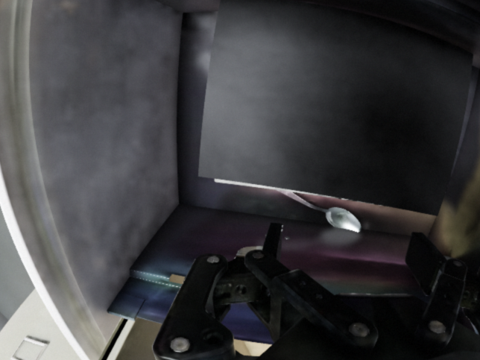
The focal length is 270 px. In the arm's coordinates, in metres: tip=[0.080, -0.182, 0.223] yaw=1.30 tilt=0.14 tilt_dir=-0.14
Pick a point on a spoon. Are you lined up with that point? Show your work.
Spoon: at (343, 218)
Spot straight below the gripper: (326, 167)
Error right in the picture ≈ 0.048 m
Error up in the picture ≈ -0.112 m
Picture right, in the arm's axes = (cos(yaw), sin(yaw)) = (cos(1.30), sin(1.30)) = (0.267, 0.964)
Picture up, in the arm's axes = (-sin(yaw), cos(yaw)) = (-0.964, 0.267)
Move = error right × picture right + error up × picture up = 0.048 × (0.267, 0.964) + (-0.112) × (-0.964, 0.267) = (0.121, 0.016) m
New position = tip + move = (0.080, -0.182) + (0.121, 0.016) = (0.201, -0.166) m
Distance to move = √(0.121² + 0.016²) = 0.122 m
Lined up (within 0.02 m)? 0.122 ≥ 0.02, so no
